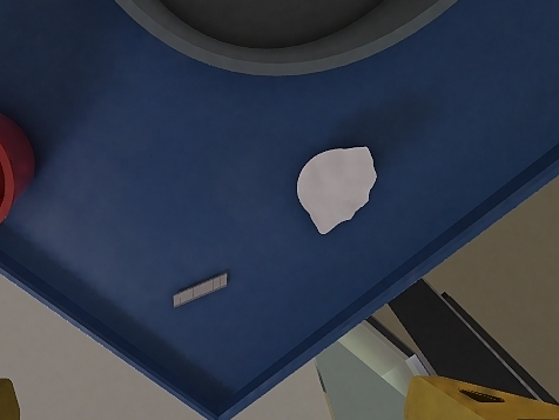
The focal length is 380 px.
Depth reading at the white cloth at (337, 197)?

21.4 centimetres

Of the spot at pixel (409, 298) and the spot at pixel (186, 226), which one is farther from the camera?

the spot at pixel (409, 298)

What's the range from the camera to the spot at pixel (429, 378)?

9.1 centimetres

